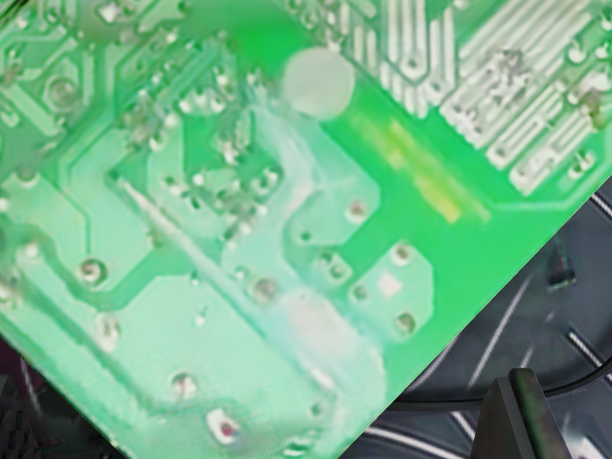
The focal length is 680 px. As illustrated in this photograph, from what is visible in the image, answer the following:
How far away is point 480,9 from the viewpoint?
0.369ft

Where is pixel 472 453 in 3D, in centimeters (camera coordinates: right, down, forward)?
(3.1, 4.2, 12.8)

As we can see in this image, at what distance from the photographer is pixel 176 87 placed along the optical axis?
10.7cm

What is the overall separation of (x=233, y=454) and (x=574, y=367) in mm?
88

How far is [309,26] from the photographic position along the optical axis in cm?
11.0

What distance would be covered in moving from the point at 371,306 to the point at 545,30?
53 mm

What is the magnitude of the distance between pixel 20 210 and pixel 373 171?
5.7 centimetres

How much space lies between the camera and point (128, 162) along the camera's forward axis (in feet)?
0.350

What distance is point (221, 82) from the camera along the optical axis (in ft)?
0.355

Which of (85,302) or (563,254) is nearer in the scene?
(85,302)

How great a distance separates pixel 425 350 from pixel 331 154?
0.035 m

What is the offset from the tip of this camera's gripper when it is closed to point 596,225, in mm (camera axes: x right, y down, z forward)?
(76, -34, 39)

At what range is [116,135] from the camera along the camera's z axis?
10.6 centimetres

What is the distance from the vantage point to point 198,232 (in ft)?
0.355

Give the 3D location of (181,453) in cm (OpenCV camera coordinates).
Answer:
(-2.0, 3.6, 10.9)

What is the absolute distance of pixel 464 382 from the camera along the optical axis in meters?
0.157

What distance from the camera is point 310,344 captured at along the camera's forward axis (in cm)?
11.0

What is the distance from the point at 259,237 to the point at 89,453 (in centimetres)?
7.8

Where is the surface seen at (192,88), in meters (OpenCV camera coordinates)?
(-0.018, -0.023, 0.108)

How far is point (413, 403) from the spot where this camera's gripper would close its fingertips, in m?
0.046

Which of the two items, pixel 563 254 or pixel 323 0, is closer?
pixel 323 0

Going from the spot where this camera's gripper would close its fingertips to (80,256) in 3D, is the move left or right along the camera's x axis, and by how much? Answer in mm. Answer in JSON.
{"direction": "left", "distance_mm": 27}

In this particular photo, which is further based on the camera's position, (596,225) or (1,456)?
(596,225)

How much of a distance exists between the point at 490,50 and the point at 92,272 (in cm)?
7.4
